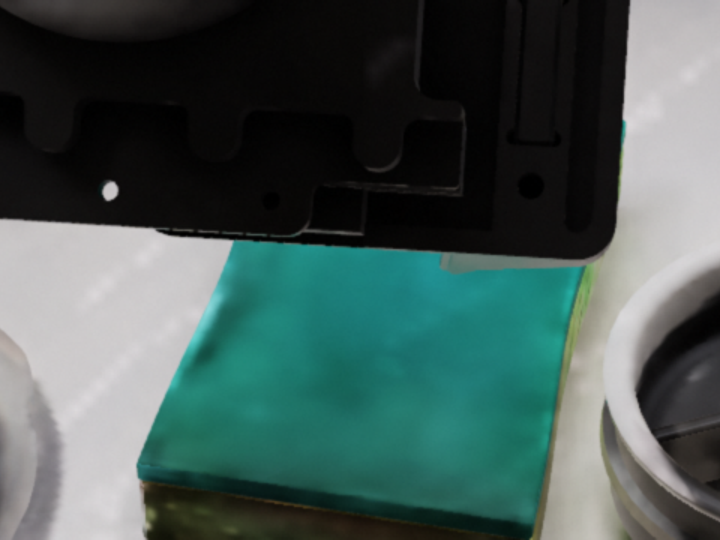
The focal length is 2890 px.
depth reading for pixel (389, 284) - 52.3 cm
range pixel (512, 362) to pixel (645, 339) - 2.4 cm
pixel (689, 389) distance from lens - 51.8 cm
